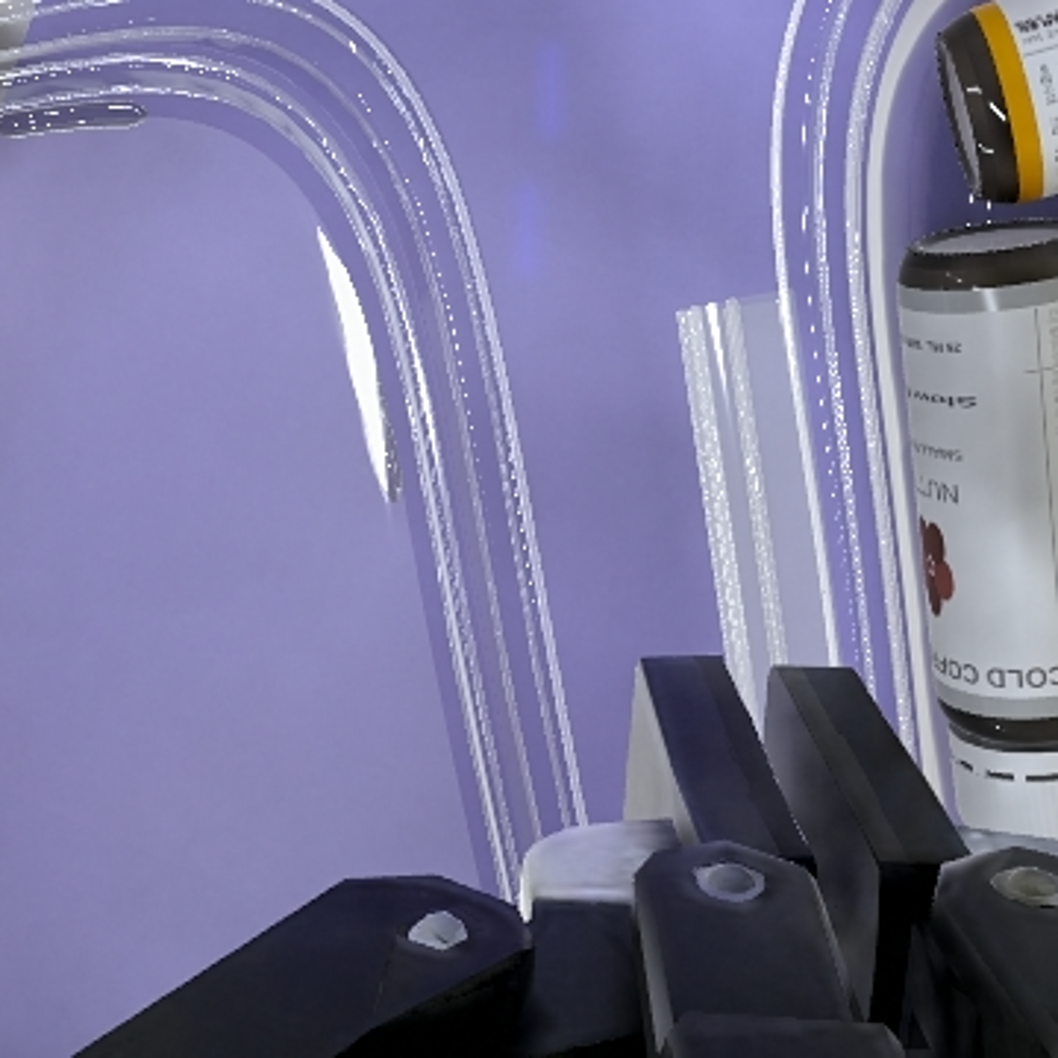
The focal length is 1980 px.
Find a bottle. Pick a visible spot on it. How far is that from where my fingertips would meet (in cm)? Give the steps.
Where the fingertips would meet: pixel (732, 771), depth ~ 16.9 cm
Bottle: pixel (988, 380), depth ~ 23.7 cm
Forward = object depth - fingertip depth = 23.7 - 16.9 = 6.8 cm
Right of the fingertips ~ 4.4 cm
Down from the fingertips ~ -3.8 cm
Distance = sqrt(forward**2 + right**2 + down**2) = sqrt(6.8**2 + 4.4**2 + (-3.8)**2) = 8.9 cm
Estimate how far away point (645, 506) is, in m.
0.28
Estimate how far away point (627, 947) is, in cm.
12.6
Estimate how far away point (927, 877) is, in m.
0.13
